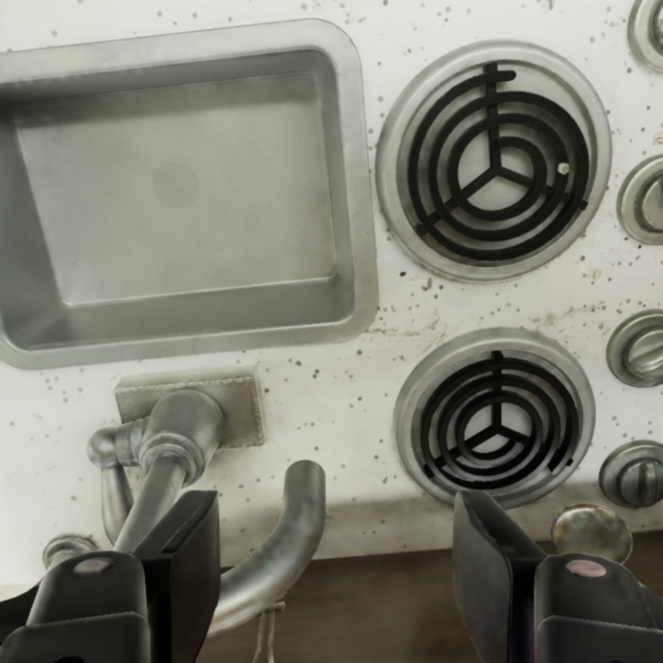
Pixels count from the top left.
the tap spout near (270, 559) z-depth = 22.2cm
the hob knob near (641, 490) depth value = 40.4cm
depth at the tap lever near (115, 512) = 35.8cm
